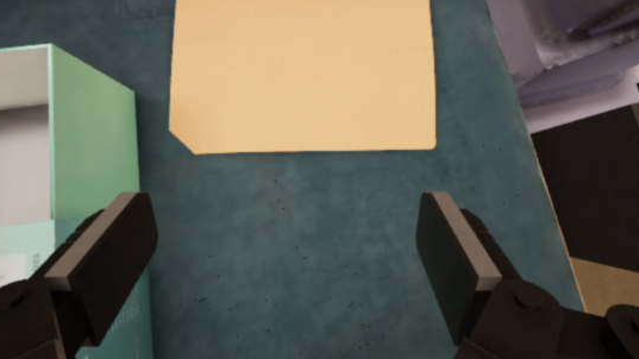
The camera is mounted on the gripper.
**Question:** distance left right from fingers to the spot at column 526, row 191? Measure in cm. Answer in JSON. Count right as positive.
**Answer:** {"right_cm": 17.0}

**Question:** Is the target, the spot at column 142, row 352, left or right of where the fingers are? Answer in JSON.
**Answer:** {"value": "left"}

**Question:** Still short of the spot at column 526, row 191 after the jaws advance 6.5 cm straight ahead? Answer in JSON.
**Answer:** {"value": true}

**Question:** Does the robot need to move its hand up or down, as its camera sees things, to point at the spot at column 142, row 352? Answer in JSON.
**Answer:** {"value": "down"}

